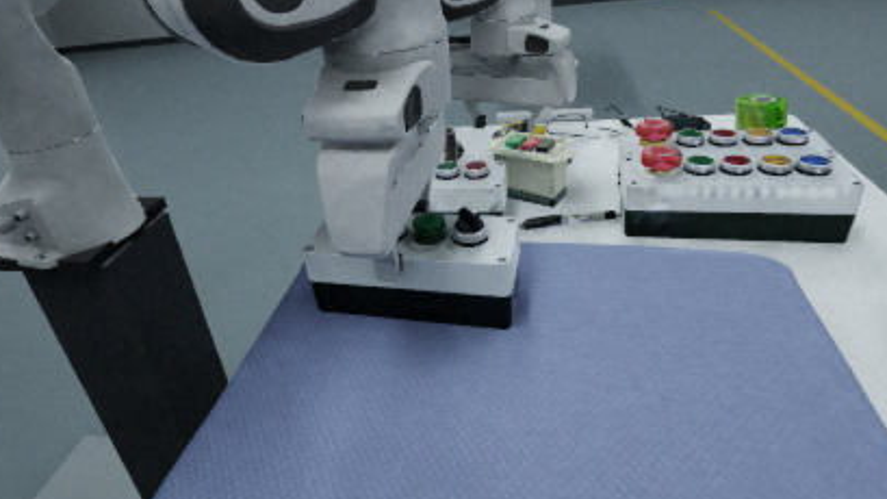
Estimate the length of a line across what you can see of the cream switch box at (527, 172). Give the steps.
Actual span ~ 8.4 cm
Edge pixels: (522, 201), (536, 134)
Apparent span = sqrt((536 - 522)**2 + (201 - 134)**2) = 68 px
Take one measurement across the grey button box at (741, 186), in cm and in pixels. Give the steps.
Actual span ~ 8.6 cm
Edge pixels: (740, 240), (743, 156)
Apparent span = sqrt((743 - 740)**2 + (240 - 156)**2) = 84 px
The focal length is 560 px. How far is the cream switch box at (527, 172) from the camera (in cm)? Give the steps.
Depth = focal length * actual span / apparent span = 560 * 8.4 / 68 = 69.2 cm
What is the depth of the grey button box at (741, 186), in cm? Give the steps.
Depth = focal length * actual span / apparent span = 560 * 8.6 / 84 = 57.3 cm
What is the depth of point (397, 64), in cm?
35.4
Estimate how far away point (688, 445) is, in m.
0.33
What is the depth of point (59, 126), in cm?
66.4
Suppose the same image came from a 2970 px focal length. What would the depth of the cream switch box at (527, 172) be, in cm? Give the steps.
Depth = focal length * actual span / apparent span = 2970 * 8.4 / 68 = 366.9 cm
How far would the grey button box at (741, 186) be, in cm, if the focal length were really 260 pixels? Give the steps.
Depth = focal length * actual span / apparent span = 260 * 8.6 / 84 = 26.6 cm
